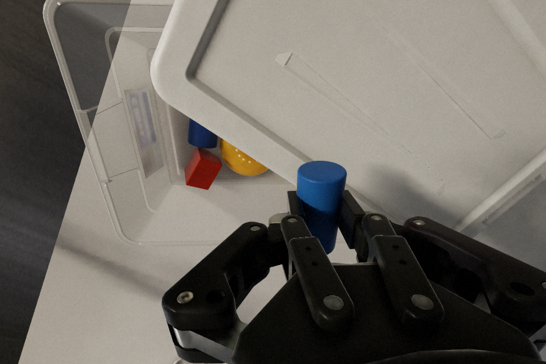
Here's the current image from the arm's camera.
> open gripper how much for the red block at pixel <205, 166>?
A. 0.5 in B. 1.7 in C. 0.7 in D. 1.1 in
B. 1.7 in
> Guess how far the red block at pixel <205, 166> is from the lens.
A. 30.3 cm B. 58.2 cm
A. 30.3 cm
